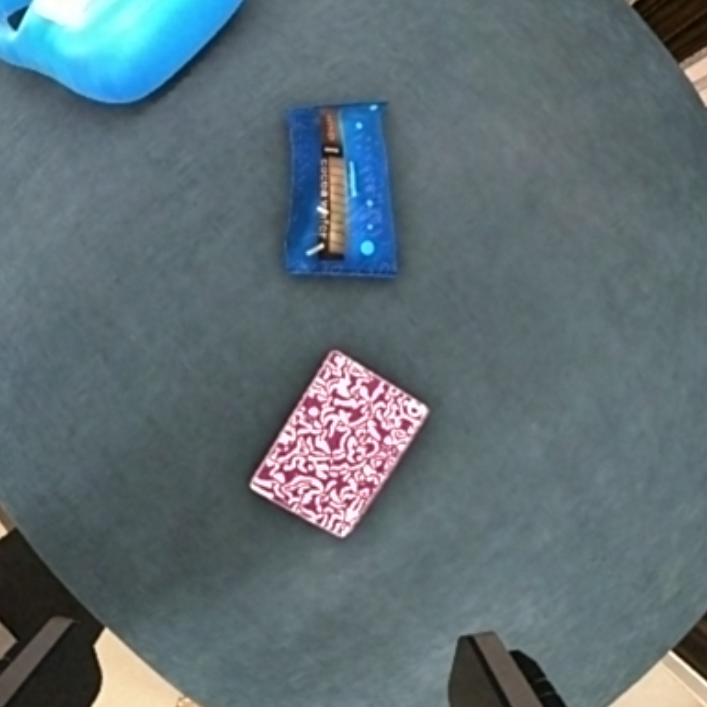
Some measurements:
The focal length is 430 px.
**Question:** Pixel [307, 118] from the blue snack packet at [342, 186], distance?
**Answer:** 2.0in

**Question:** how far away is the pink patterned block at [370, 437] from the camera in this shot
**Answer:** 9.2in

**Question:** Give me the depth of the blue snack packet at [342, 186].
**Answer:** 8.9in

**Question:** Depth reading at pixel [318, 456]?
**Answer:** 9.1in

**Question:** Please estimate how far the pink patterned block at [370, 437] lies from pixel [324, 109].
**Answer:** 7.7in

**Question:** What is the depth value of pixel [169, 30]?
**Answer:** 7.0in

